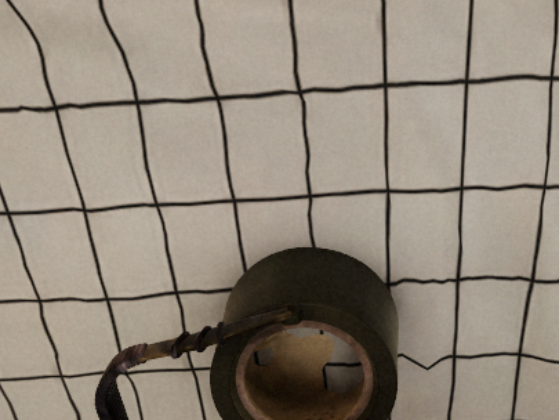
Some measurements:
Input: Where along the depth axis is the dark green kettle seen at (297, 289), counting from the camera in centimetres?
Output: 15.3 cm
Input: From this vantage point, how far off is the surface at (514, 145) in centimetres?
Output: 16.7 cm
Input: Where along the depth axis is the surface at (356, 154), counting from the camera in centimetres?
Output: 18.4 cm
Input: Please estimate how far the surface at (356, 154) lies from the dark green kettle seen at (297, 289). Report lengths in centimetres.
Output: 7.3 cm
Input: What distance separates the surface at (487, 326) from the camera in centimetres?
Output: 18.6 cm
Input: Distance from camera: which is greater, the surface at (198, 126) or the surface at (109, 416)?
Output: the surface at (198, 126)
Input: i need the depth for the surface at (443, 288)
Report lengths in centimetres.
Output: 18.3 cm
